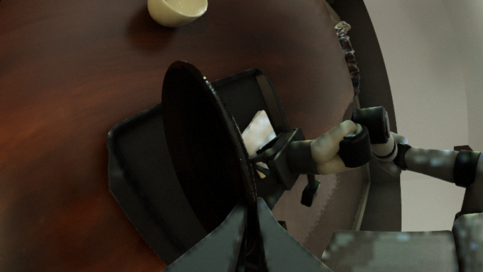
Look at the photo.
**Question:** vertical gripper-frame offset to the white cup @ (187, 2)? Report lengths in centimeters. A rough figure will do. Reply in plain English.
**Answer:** In the gripper's frame, the white cup sits relative to its pointing line, up or down, at 19 cm up.

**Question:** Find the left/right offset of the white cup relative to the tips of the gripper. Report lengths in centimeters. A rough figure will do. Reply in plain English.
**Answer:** The sideways correction needed to align the end effector with the white cup is 12 cm left.

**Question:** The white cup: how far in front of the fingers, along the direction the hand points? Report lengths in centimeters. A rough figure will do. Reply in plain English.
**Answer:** The white cup lies ahead of the gripper tips, along the gripper axis, by 30 cm.

